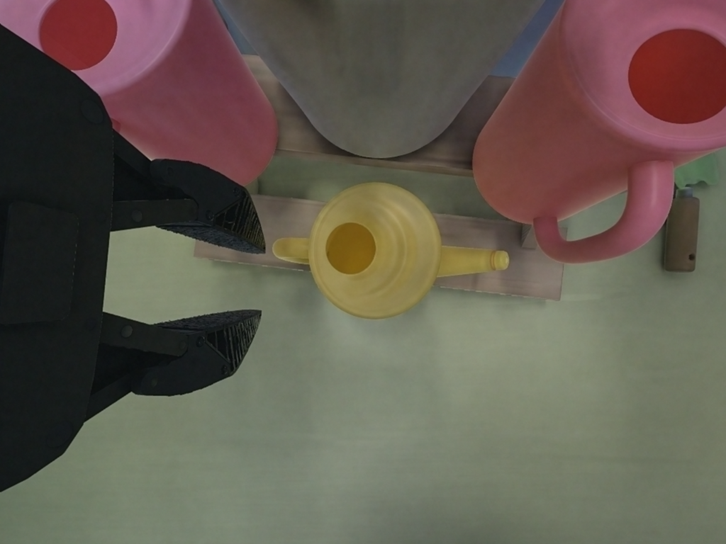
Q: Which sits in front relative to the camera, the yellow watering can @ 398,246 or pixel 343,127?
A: pixel 343,127
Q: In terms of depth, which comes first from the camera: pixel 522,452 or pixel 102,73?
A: pixel 102,73
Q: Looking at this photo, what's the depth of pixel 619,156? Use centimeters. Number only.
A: 13.2
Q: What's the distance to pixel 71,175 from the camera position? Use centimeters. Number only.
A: 6.1
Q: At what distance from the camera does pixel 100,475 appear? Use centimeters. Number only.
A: 37.9
